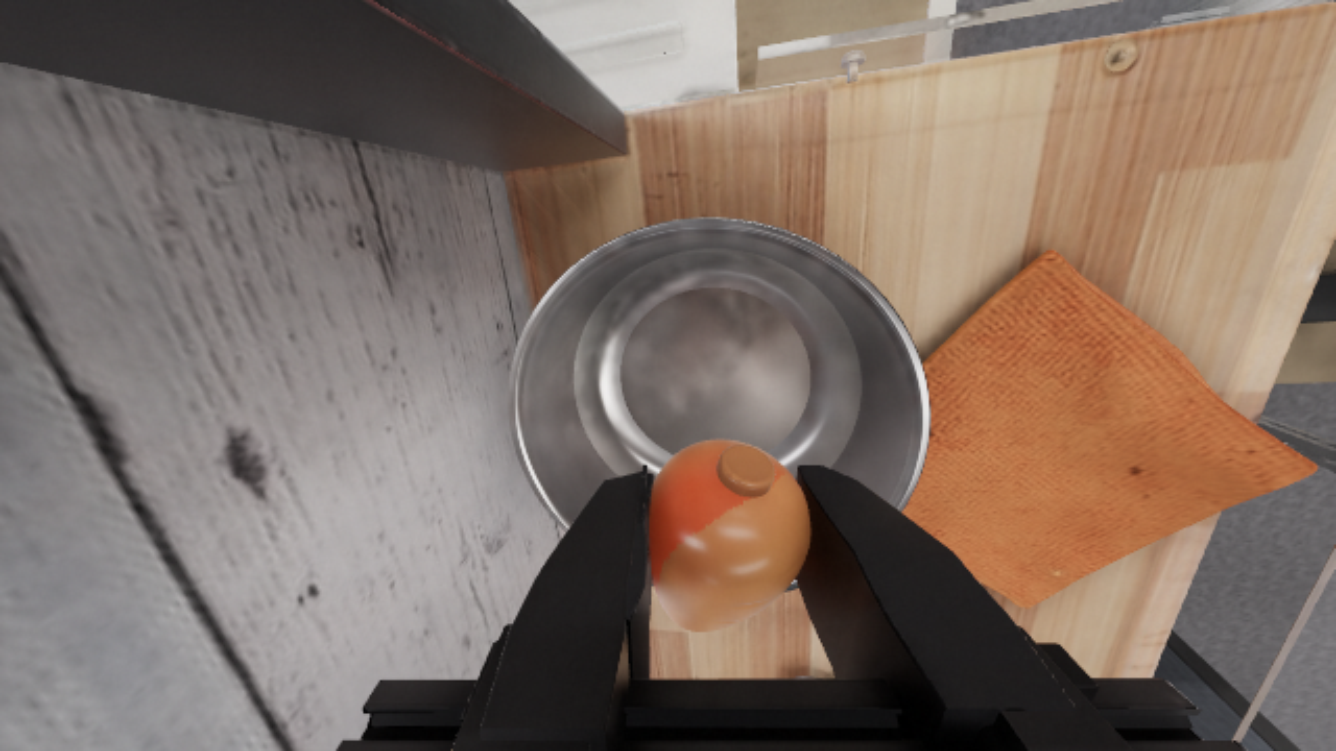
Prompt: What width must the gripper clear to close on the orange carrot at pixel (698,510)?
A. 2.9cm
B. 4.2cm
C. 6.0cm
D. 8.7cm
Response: A. 2.9cm

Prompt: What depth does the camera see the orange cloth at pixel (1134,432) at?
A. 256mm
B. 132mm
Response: B. 132mm

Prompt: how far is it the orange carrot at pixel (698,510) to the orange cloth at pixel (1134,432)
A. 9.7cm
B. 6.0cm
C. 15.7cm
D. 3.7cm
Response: C. 15.7cm

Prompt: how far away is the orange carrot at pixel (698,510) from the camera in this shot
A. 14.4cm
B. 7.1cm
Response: B. 7.1cm

